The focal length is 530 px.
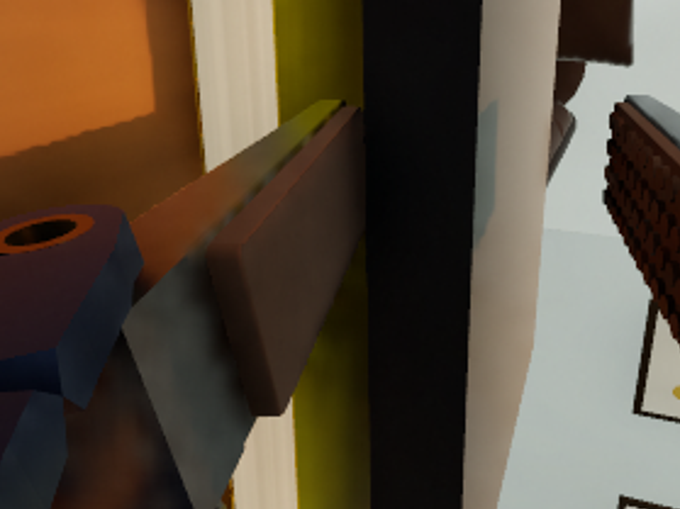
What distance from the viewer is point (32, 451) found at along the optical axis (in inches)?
1.05

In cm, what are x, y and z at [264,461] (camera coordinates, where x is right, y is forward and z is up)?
(-1.3, 12.4, -4.4)

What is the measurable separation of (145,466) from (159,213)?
23 mm

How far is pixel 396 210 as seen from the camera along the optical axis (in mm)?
90

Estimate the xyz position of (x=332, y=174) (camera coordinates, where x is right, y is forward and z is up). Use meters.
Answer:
(0.000, 0.077, 0.012)

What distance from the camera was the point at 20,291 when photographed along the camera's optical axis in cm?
3.6

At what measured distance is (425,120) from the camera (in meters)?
0.083

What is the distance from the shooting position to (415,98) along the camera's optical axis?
83 millimetres

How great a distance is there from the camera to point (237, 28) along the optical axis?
9.7 centimetres

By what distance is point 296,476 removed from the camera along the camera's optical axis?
0.120 metres

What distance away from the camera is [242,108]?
102 mm

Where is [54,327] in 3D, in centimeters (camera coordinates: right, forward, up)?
(-1.3, 3.2, -0.3)

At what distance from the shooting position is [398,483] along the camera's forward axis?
108mm

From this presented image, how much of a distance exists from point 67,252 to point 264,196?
23 millimetres
